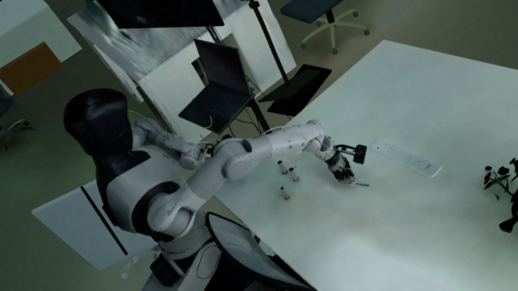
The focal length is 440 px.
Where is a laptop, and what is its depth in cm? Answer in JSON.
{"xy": [221, 64], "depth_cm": 207.8}
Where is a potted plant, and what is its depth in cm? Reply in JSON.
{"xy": [504, 227], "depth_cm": 118.9}
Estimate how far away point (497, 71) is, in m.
1.802
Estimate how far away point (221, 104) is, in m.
2.104
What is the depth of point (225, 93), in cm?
215.5
